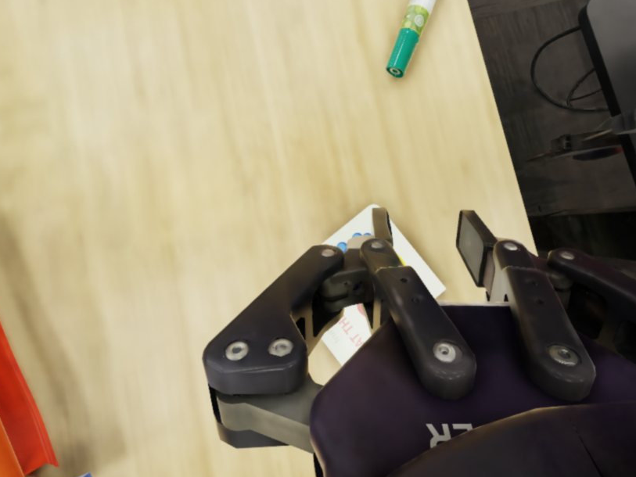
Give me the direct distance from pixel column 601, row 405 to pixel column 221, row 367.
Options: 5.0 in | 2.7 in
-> 2.7 in
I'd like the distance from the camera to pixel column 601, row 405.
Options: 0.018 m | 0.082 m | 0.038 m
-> 0.038 m
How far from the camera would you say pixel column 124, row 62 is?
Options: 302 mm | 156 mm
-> 302 mm
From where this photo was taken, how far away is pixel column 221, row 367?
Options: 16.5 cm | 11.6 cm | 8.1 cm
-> 8.1 cm
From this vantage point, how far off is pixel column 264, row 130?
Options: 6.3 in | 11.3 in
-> 11.3 in
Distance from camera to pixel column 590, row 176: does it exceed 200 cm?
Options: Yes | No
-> No
